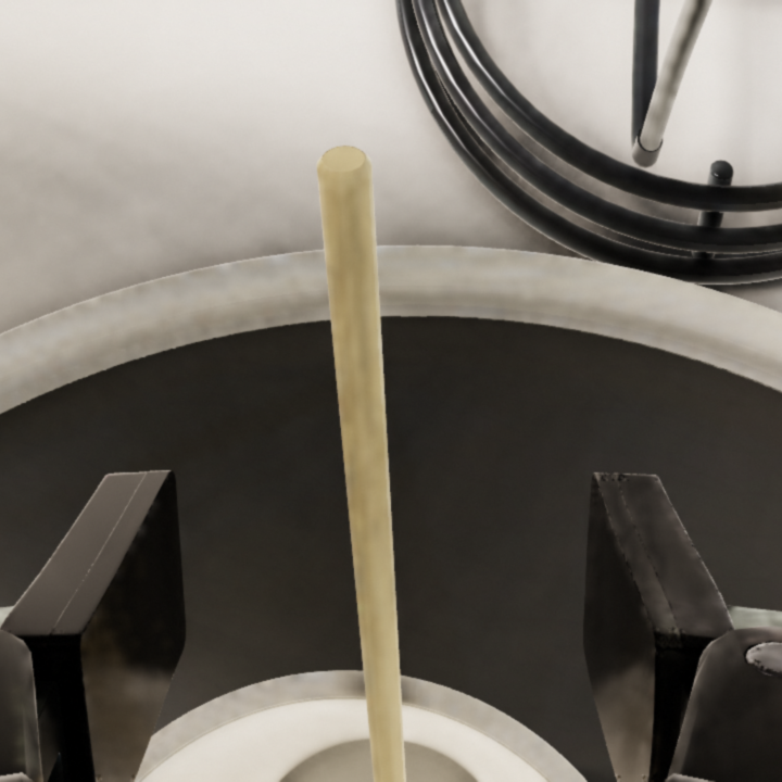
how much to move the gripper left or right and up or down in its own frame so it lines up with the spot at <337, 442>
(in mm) left by 16 millimetres, down by 45 millimetres
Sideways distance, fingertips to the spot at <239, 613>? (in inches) left by 1.5 inches
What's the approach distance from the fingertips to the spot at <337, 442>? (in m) 0.152 metres
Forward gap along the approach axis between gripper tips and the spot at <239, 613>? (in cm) 13.2 centimetres
